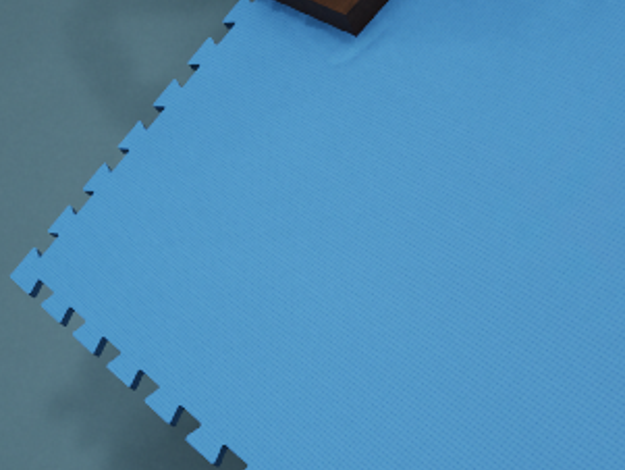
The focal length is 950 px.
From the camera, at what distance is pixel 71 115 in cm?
160.1

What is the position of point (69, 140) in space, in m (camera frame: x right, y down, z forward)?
(-0.408, -0.161, 1.574)

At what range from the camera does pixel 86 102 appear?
63.03 inches

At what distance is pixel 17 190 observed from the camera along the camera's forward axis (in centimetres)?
156.7

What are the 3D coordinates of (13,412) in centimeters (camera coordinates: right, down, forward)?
(-43.8, 26.1, 134.4)

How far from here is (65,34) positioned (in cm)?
171.1

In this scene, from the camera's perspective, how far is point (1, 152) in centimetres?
162.9

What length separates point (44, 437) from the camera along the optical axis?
1302mm

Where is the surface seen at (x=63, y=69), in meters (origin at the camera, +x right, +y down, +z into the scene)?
(-0.442, -0.296, 1.667)

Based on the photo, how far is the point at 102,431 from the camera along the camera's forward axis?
1.27 meters

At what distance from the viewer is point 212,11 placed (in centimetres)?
158.2

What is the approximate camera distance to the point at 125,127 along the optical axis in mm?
1535
